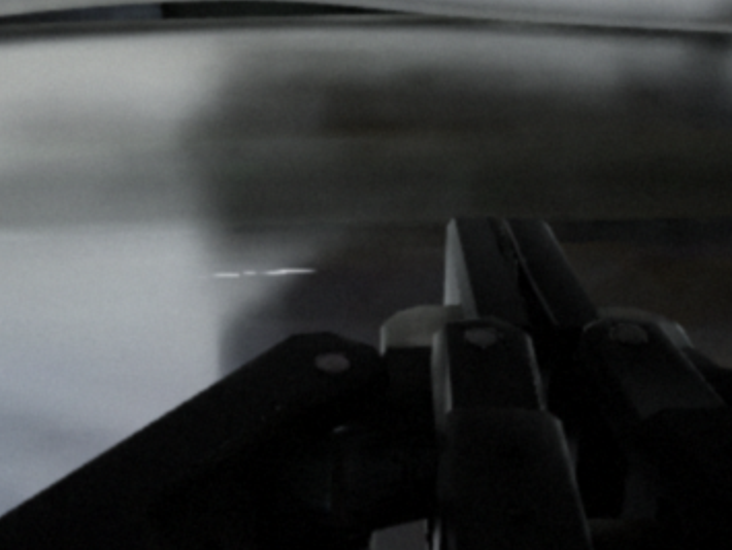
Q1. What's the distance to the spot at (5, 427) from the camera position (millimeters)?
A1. about 264 mm

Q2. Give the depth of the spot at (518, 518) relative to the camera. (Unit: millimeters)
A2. about 92 mm

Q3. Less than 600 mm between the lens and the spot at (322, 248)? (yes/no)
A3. yes

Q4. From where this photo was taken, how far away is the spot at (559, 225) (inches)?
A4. about 10 in

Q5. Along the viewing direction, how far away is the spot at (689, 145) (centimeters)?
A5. about 27 cm

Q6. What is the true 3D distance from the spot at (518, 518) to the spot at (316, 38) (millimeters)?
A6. about 197 mm

